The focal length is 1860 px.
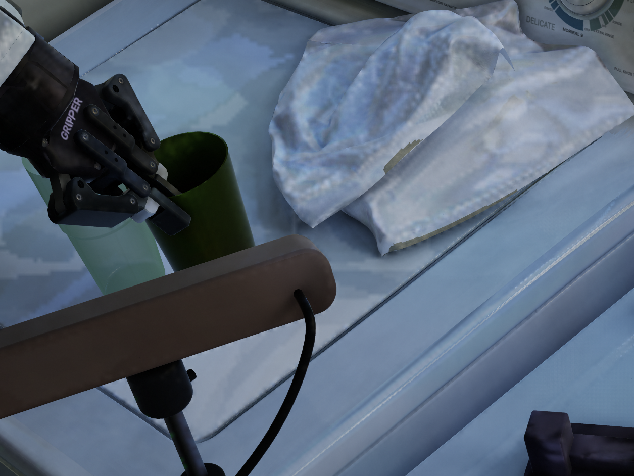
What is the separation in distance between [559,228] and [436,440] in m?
0.192

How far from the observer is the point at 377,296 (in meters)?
1.417

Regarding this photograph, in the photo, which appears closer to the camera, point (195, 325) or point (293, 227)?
point (195, 325)

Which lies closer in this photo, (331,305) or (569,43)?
(331,305)

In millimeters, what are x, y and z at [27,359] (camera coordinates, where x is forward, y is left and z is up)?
(797, 124, -52)

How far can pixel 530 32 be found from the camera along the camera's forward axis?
1.571 meters

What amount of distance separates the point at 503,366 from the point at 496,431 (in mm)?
128

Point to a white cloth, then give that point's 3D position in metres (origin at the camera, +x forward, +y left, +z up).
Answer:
[377, 130], at (1.504, -0.049, 0.087)

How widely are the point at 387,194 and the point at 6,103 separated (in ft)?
1.208

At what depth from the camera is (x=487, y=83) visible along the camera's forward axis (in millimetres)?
1495

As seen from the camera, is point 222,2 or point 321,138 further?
point 222,2

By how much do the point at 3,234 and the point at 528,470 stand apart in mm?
588

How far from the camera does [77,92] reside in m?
1.258

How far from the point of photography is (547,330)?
4.623 feet

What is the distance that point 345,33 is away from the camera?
5.531 ft

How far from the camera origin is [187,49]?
1.775 m

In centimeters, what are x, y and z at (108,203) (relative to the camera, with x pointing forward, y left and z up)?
(123.3, 13.8, 2.3)

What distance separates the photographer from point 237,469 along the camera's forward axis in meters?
1.305
